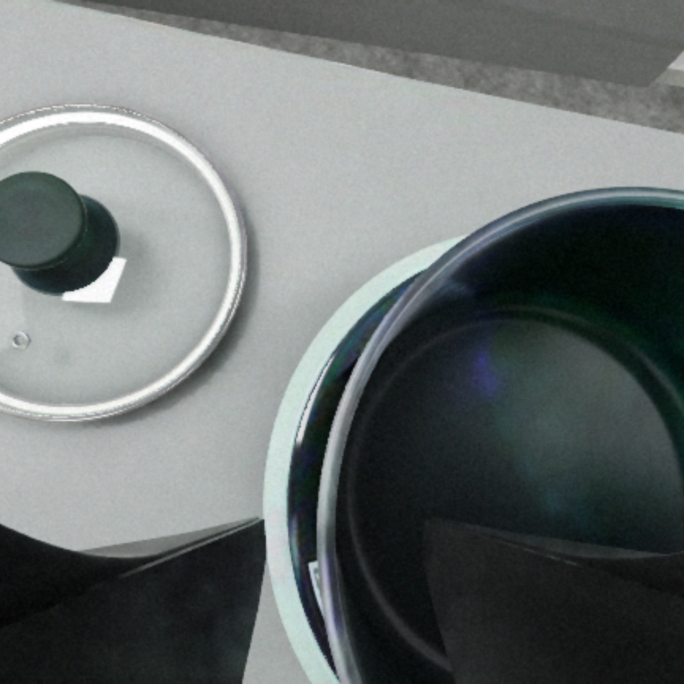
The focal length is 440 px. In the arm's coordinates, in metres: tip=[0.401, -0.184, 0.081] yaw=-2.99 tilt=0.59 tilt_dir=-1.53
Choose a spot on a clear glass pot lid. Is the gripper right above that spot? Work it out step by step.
Clear glass pot lid: pixel (103, 231)
Where the gripper would land: (330, 499)
Offset right in the picture ~ -0.118 m
Offset up in the picture ~ 0.128 m
Picture right, in the arm's axes = (cos(yaw), sin(yaw)) = (cos(-2.99), sin(-2.99)) = (-0.989, -0.151)
Picture up, in the arm's axes = (-sin(yaw), cos(yaw)) = (0.151, -0.989)
Move = offset right * picture right + offset up * picture up = -0.118 * (-0.989, -0.151) + 0.128 * (0.151, -0.989) = (0.136, -0.109) m
Goal = tip + move = (0.401, -0.184) + (0.136, -0.109) = (0.537, -0.293) m
Distance to move = sqrt(0.136**2 + (-0.109)**2) = 0.174 m
Lined up (within 0.02 m)? 0.174 >= 0.02, so no
